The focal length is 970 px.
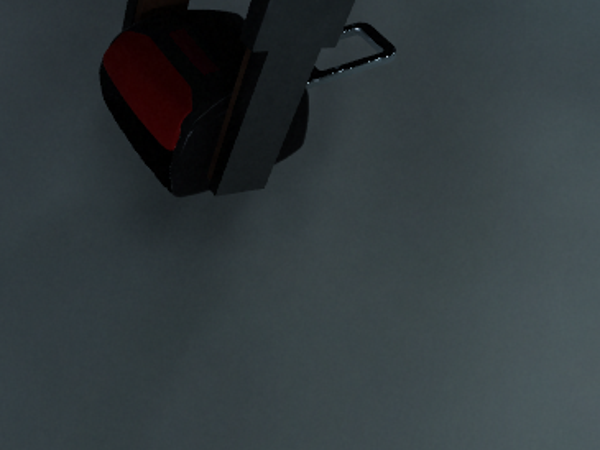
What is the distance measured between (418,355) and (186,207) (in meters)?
0.088

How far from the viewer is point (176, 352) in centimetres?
27.0

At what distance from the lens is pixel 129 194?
0.309 m

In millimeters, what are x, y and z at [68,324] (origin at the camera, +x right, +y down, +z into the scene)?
(-64, 27, 273)

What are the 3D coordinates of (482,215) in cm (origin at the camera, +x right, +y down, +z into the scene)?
(6.0, -0.3, 31.6)

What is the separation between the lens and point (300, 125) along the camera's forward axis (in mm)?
272

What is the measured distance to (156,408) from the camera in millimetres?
257

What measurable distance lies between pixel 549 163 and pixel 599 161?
0.061ft

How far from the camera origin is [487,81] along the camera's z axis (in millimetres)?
367

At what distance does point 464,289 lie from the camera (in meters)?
0.293

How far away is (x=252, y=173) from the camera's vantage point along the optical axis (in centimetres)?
26.1

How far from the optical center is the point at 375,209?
12.36 inches

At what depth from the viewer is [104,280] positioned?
0.935ft

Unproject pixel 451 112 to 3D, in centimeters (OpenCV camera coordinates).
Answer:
(5.6, -4.1, 35.2)
